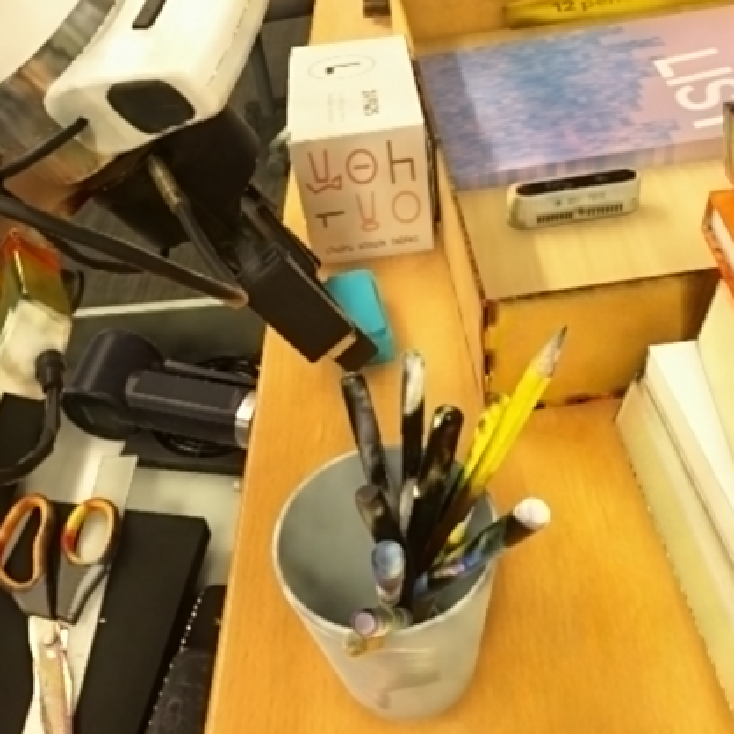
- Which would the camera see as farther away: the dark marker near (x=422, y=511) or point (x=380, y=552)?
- The dark marker near (x=422, y=511).
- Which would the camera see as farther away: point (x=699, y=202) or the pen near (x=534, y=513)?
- Point (x=699, y=202).
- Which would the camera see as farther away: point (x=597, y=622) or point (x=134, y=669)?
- Point (x=134, y=669).
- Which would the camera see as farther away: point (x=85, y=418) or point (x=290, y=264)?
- Point (x=85, y=418).
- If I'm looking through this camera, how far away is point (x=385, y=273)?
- 535 millimeters.
